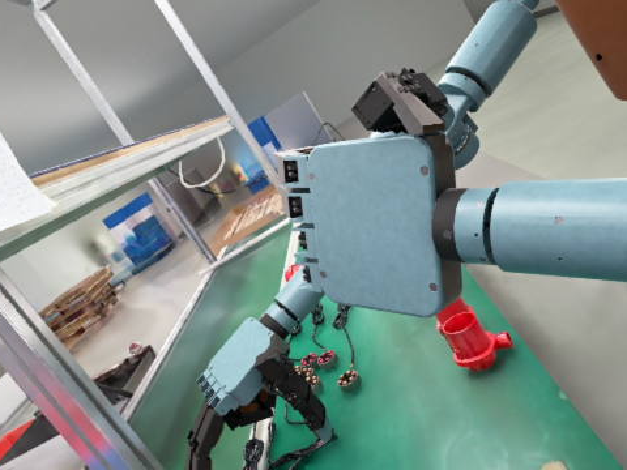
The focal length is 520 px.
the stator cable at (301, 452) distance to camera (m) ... 0.70
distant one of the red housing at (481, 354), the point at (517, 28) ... point at (517, 28)
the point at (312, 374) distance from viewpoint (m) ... 0.87
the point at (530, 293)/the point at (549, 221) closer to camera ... point at (549, 221)
